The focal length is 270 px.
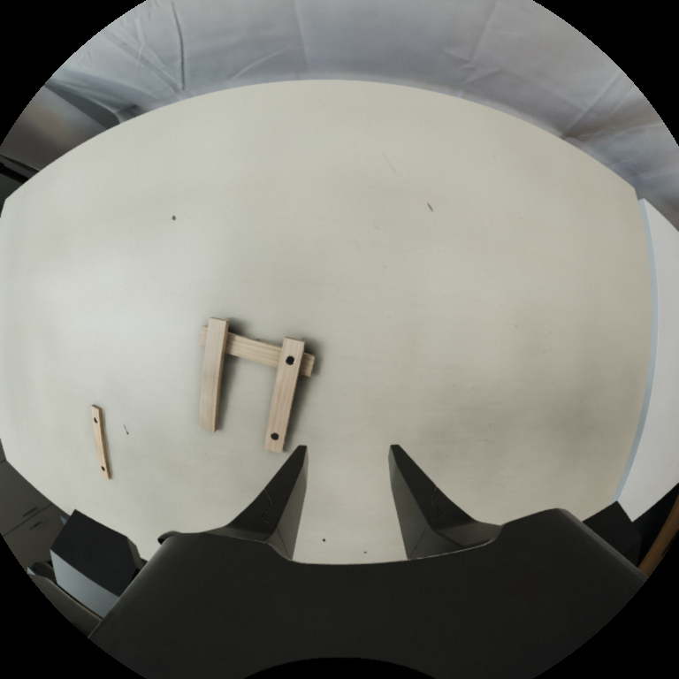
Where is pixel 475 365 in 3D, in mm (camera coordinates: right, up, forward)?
(129, -25, 234)

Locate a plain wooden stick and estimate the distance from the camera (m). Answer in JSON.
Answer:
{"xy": [211, 386], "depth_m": 0.224}

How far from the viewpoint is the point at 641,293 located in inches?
8.93

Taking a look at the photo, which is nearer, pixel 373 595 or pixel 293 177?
pixel 373 595

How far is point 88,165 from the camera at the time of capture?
0.721ft

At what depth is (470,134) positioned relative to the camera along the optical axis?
0.720ft

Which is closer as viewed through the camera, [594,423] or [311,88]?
[311,88]

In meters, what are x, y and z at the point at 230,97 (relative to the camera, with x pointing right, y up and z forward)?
(-0.135, 0.298, 0.217)

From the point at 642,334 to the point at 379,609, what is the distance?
0.528 meters

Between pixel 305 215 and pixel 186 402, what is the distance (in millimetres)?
216

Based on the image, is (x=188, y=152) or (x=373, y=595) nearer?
(x=373, y=595)

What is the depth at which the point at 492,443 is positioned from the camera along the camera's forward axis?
23.8 centimetres

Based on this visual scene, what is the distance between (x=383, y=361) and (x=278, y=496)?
16.6cm

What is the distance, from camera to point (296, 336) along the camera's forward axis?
0.764 ft

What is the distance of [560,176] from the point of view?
0.220m

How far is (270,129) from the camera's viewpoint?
0.221 metres

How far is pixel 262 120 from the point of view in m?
0.220

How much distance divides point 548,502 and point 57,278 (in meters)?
0.771
